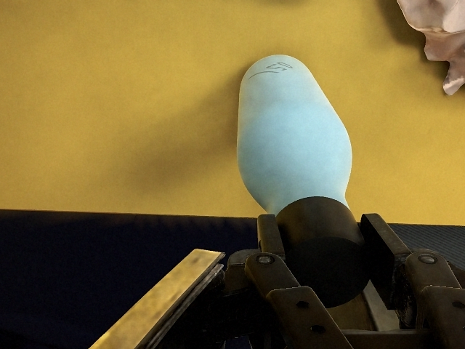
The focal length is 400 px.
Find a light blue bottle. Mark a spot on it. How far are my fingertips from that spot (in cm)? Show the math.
Where the fingertips would meet: at (314, 233), depth ~ 17.1 cm
Light blue bottle: at (281, 170), depth ~ 19.5 cm
Ahead = object depth - fingertip depth = 19.5 - 17.1 = 2.4 cm
Right of the fingertips ~ -1.1 cm
Down from the fingertips ~ -2.7 cm
Distance = sqrt(ahead**2 + right**2 + down**2) = sqrt(2.4**2 + (-1.1)**2 + (-2.7)**2) = 3.8 cm
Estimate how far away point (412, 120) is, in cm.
41.1
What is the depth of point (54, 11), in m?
0.360
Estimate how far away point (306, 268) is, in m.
0.150
